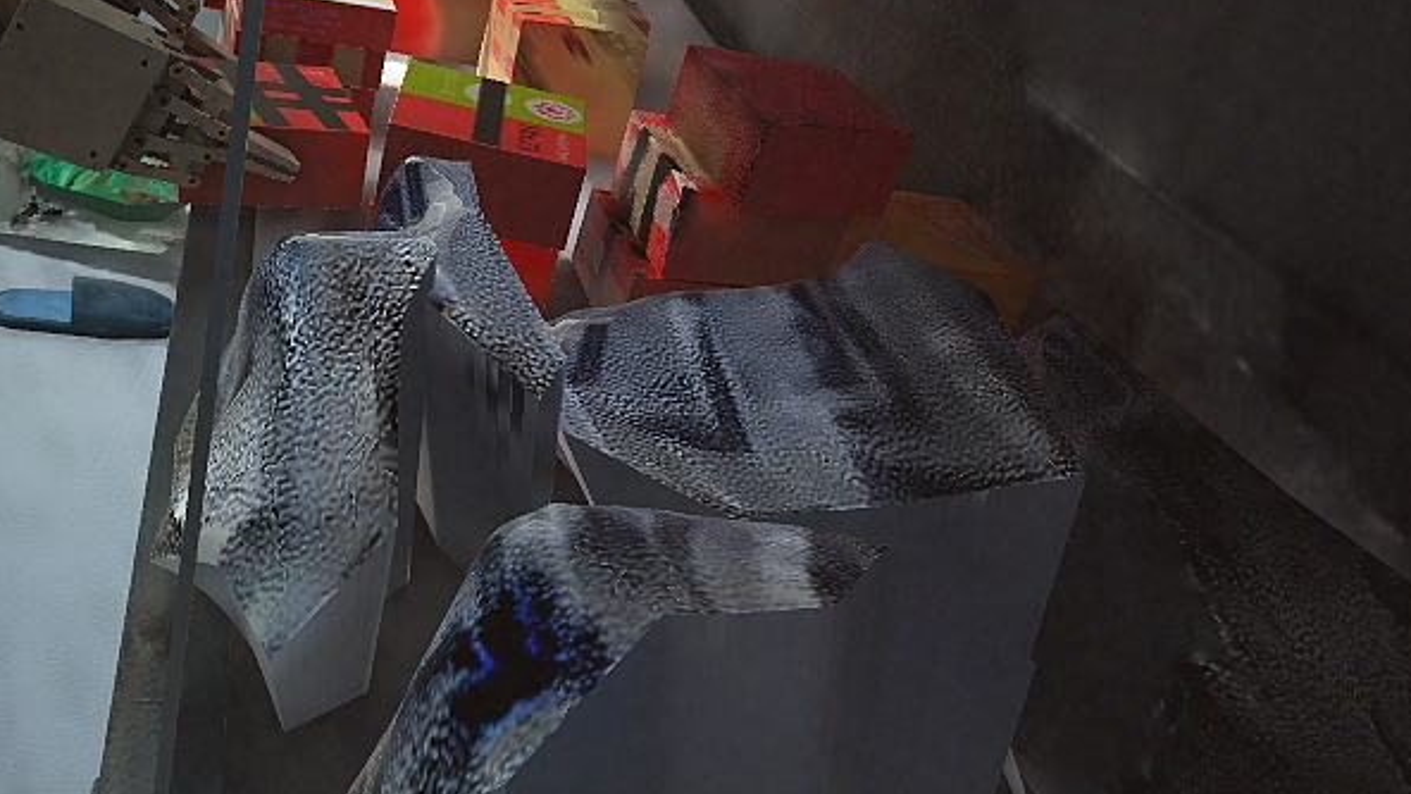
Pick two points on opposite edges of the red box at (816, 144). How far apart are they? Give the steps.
True size ≈ 15.4 cm
Opposite edges: (665, 119), (905, 159)
Size in pixels = √((905 − 665)² + (159 − 119)²) = 243 px
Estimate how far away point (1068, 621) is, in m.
0.544
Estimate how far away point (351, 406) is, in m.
0.498
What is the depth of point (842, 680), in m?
0.350
